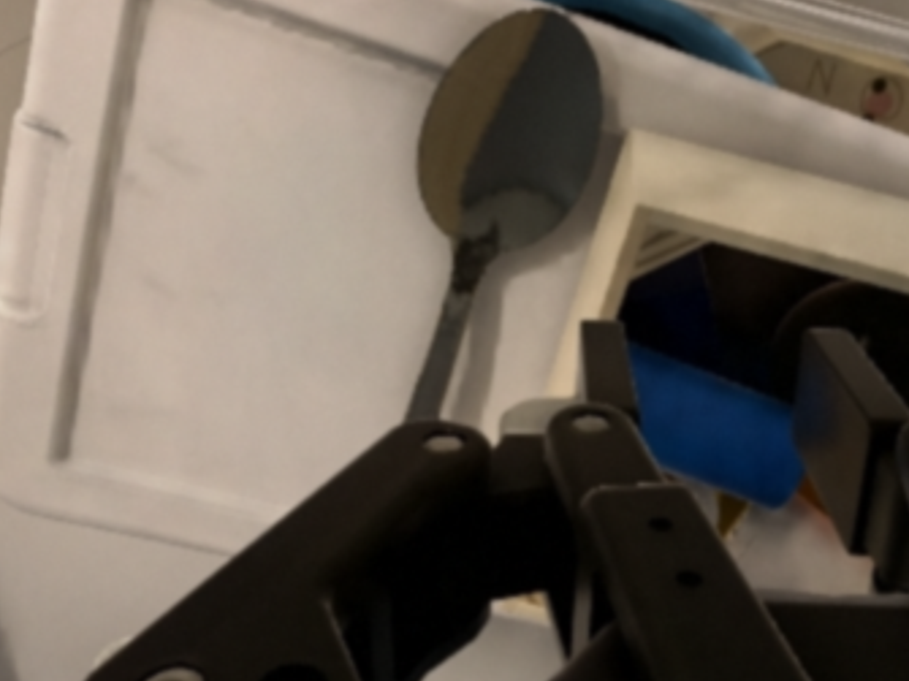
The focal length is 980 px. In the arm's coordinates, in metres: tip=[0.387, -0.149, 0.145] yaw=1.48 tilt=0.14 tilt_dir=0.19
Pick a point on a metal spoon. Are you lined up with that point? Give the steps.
Metal spoon: pixel (484, 145)
Going straight down, the gripper lands at: (657, 239)
Offset right in the picture ≈ -0.041 m
Offset up in the picture ≈ 0.002 m
Picture right, in the arm's axes = (cos(yaw), sin(yaw)) = (cos(1.48), sin(1.48)) = (0.091, 0.996)
Picture up, in the arm's axes = (-sin(yaw), cos(yaw)) = (-0.996, 0.091)
Move = offset right × picture right + offset up × picture up = -0.041 × (0.091, 0.996) + 0.002 × (-0.996, 0.091) = (-0.006, -0.041) m
Target = tip + move = (0.387, -0.149) + (-0.006, -0.041) = (0.381, -0.190) m
Distance to move = √((-0.006)² + (-0.041)²) = 0.041 m
Lined up (within 0.02 m)? 0.041 ≥ 0.02, so no
